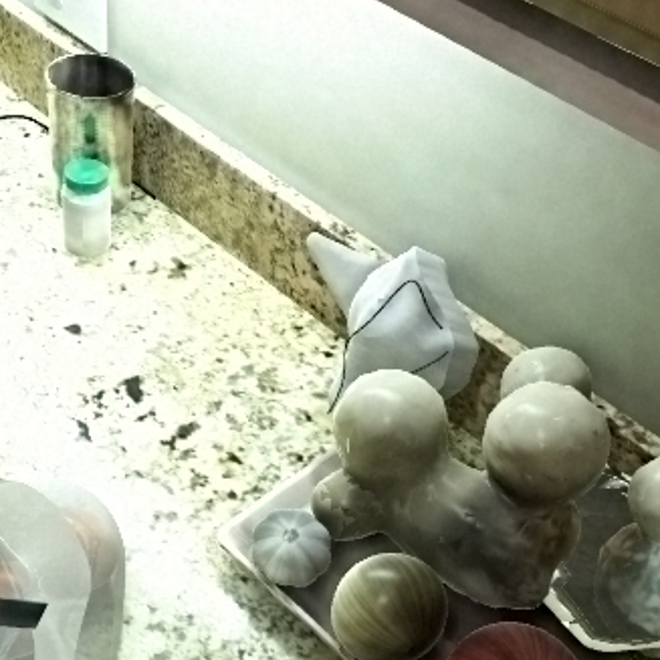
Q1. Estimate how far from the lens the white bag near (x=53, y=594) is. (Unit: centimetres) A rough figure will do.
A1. 62

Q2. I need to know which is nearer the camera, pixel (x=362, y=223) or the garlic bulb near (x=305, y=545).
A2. garlic bulb near (x=305, y=545)

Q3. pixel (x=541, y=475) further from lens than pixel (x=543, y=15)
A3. Yes.

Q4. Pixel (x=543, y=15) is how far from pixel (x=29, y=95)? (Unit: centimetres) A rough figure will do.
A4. 94

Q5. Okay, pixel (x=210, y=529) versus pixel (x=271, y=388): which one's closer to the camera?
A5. pixel (x=210, y=529)

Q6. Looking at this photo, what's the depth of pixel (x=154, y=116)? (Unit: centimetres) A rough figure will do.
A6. 103

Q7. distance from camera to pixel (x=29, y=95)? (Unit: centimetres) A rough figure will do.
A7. 118

